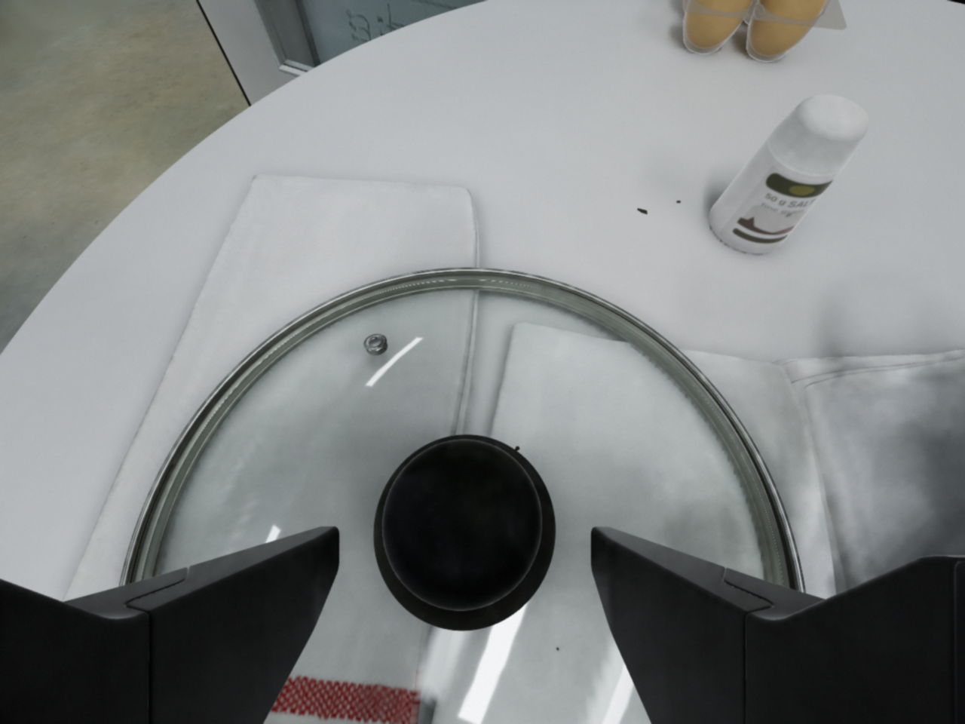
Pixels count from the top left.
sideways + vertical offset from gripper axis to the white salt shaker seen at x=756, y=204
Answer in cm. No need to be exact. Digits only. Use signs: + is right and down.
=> 15, -13
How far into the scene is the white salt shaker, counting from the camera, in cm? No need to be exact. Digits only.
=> 21
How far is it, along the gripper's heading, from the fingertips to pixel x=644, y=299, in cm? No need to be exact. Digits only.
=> 12
